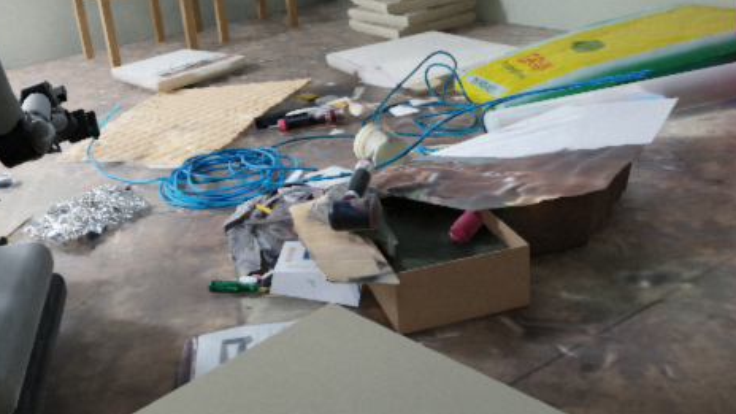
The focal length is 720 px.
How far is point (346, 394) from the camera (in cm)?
49.5
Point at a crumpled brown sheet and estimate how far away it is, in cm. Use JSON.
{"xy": [576, 194], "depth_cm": 144.7}
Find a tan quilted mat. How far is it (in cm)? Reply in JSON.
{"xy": [145, 143], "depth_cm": 247.0}
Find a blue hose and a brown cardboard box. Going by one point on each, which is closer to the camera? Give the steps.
Blue hose: at (475, 129), depth ~ 213.3 cm
Brown cardboard box: at (410, 300), depth ~ 128.4 cm
Comparison: 128.4 < 213.3
Closer to the camera: brown cardboard box
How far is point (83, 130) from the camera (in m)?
1.649
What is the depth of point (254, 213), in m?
1.775
